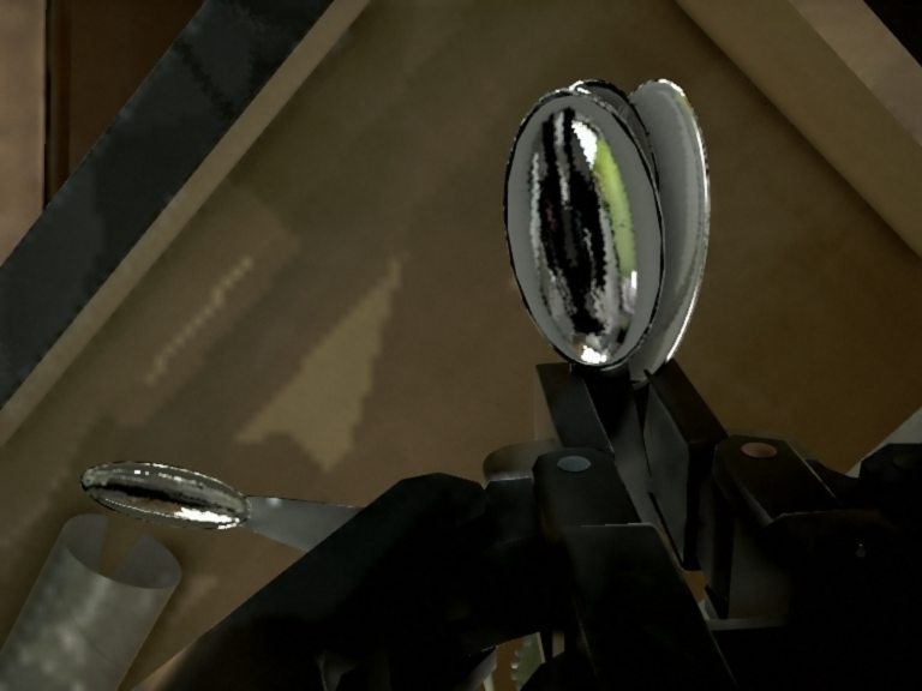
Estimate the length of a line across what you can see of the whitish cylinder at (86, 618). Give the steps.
Physical size ~ 4.6 cm
Endpoints: (31, 590), (141, 646)
Apparent size = sqrt((141 - 31)**2 + (646 - 590)**2) = 123 px
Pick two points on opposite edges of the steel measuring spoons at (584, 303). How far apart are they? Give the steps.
Physical size ~ 2.8 cm
Endpoints: (523, 302), (694, 305)
Apparent size = sqrt((694 - 523)**2 + (305 - 302)**2) = 171 px
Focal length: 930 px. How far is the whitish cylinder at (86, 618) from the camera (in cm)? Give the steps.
Distance = focal length * physical size / apparent size = 930 * 4.6 / 123 = 34.8 cm
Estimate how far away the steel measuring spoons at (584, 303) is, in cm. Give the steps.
Distance = focal length * physical size / apparent size = 930 * 2.8 / 171 = 15.2 cm
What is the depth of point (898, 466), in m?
0.120
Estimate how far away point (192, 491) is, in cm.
17.3
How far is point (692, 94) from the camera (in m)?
0.324
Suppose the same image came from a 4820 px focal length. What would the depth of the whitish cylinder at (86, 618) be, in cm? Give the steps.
Distance = focal length * physical size / apparent size = 4820 * 4.6 / 123 = 180.3 cm
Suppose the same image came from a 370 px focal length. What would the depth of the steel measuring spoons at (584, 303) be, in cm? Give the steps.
Distance = focal length * physical size / apparent size = 370 * 2.8 / 171 = 6.1 cm
